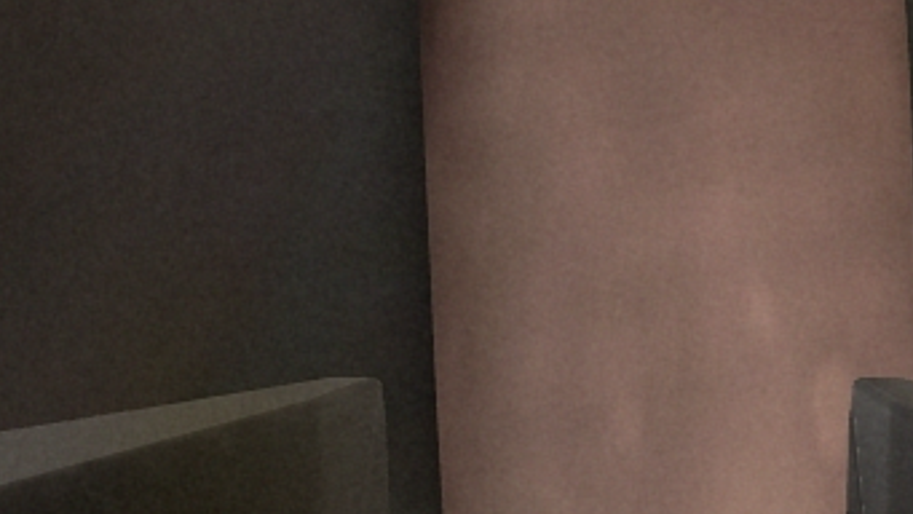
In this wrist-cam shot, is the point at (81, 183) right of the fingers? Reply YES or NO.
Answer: NO
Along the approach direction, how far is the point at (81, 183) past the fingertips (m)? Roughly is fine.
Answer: 0.06
